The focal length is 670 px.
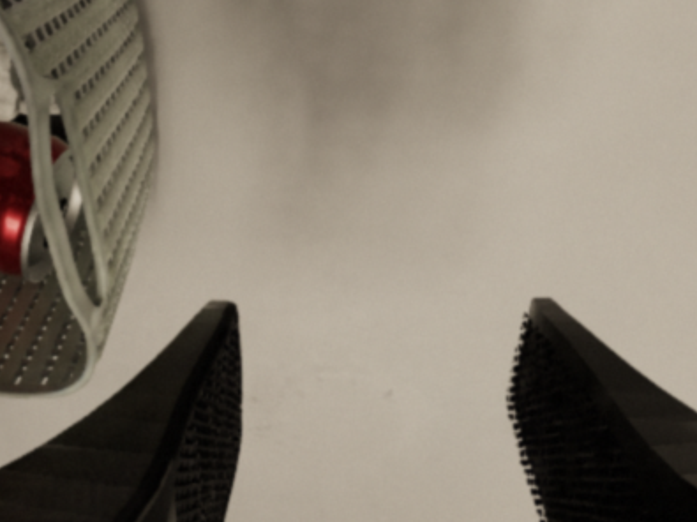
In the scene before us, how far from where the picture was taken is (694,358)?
0.950 ft

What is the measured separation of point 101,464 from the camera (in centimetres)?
6.4

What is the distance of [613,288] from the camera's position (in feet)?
0.892

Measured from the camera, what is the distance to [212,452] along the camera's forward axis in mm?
93

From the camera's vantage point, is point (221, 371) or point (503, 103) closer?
point (221, 371)

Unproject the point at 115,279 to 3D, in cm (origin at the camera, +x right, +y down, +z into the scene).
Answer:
(-7.5, 0.6, 20.9)

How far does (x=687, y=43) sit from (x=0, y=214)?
0.245m

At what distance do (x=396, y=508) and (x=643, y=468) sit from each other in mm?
343

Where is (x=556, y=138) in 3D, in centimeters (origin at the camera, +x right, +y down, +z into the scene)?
(7.6, -4.5, 23.5)

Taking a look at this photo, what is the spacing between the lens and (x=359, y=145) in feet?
0.812

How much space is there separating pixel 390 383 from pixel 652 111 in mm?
175

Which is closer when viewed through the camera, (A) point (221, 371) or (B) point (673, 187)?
(A) point (221, 371)

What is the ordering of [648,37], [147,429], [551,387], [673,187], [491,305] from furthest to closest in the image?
[491,305] → [673,187] → [648,37] → [551,387] → [147,429]

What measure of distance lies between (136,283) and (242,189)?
0.253 ft

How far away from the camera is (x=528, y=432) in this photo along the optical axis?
10.7cm

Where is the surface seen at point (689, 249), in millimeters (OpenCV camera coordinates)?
(141, -6, 255)

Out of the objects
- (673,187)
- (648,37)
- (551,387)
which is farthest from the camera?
(673,187)

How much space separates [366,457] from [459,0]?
0.246 metres

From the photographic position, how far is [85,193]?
0.174 meters

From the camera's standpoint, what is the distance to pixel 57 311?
0.790 feet

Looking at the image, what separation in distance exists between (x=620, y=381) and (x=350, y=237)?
0.193 metres

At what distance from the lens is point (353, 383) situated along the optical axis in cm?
32.4
